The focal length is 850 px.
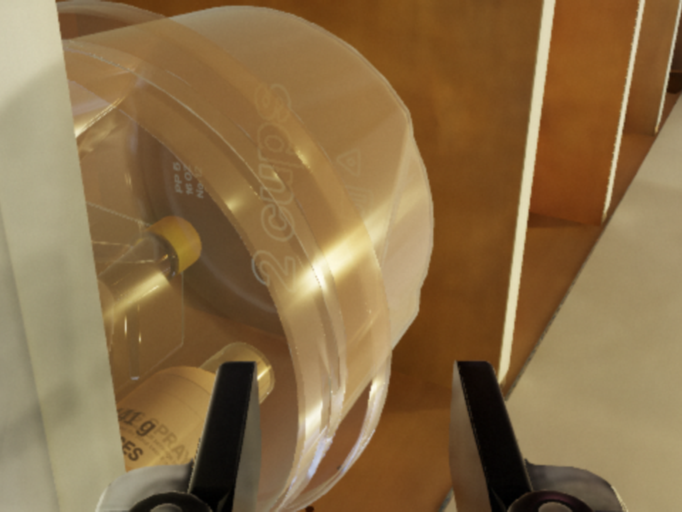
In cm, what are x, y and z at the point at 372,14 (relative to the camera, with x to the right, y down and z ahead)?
(1.6, -11.8, 41.7)

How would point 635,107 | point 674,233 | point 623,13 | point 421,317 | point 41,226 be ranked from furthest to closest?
point 635,107 → point 674,233 → point 623,13 → point 421,317 → point 41,226

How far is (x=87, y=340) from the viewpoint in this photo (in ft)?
0.502

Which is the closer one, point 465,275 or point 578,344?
point 465,275

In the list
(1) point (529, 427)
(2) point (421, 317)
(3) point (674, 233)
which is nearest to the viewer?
(1) point (529, 427)

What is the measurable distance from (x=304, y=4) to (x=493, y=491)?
35.7 centimetres

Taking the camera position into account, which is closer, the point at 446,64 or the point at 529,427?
the point at 446,64

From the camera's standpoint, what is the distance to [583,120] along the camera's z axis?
65.0cm

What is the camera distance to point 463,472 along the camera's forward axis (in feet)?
0.445

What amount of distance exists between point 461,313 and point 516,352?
0.077 metres

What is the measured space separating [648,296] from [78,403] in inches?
19.33

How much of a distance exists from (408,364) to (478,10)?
0.683ft

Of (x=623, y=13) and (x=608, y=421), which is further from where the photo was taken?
(x=623, y=13)

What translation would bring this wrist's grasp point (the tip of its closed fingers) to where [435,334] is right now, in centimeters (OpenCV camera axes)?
(5.1, 1.8, 32.8)

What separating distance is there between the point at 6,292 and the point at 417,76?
0.314 meters

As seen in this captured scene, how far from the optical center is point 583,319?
545mm

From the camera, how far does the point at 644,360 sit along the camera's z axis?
0.509 m

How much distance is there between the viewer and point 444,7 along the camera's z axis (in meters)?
0.398

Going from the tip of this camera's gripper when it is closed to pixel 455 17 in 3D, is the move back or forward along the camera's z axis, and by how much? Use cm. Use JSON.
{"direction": "forward", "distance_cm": 24.4}

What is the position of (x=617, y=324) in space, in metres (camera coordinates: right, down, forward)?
(0.175, 0.044, 0.541)

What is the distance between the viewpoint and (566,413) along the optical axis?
46.1cm

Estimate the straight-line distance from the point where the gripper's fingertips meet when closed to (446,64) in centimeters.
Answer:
28.6

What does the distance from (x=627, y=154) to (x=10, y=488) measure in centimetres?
76.4

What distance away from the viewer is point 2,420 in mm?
139

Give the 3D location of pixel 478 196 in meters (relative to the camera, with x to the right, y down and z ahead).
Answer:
(0.069, -0.030, 0.432)

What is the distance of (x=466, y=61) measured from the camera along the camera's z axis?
1.326 ft

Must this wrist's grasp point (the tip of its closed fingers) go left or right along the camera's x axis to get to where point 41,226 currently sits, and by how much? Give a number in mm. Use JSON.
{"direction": "left", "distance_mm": 51}
